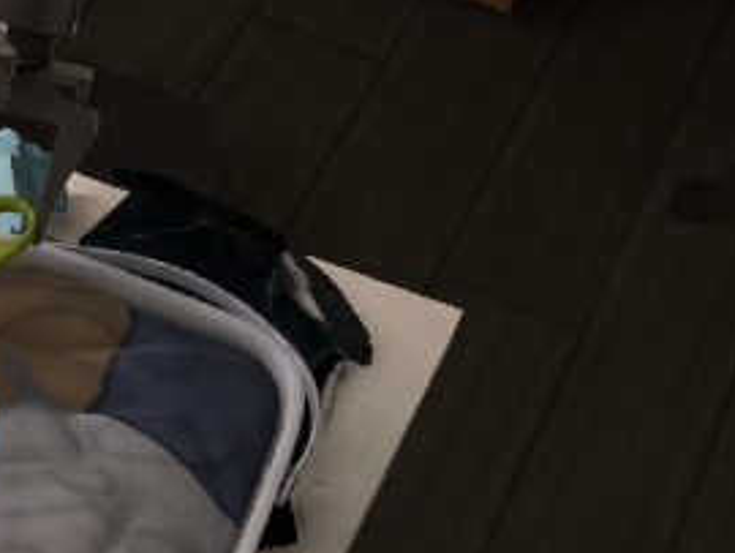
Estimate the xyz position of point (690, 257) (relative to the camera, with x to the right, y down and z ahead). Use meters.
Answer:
(0.382, -0.022, 3.078)

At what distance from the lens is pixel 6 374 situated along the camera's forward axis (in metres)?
1.414

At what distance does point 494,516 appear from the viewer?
2734 mm

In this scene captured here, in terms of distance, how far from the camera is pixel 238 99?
3112mm

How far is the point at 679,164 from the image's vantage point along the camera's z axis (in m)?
3.191

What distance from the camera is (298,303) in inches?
72.18

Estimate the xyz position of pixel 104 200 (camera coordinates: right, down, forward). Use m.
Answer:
(-0.194, -0.057, 1.887)

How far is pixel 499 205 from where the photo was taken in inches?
121.02

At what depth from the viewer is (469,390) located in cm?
285.4

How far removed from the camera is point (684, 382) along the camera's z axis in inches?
115.37

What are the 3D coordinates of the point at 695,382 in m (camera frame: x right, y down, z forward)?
(0.371, 0.121, 2.934)

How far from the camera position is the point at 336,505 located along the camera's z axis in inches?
68.08
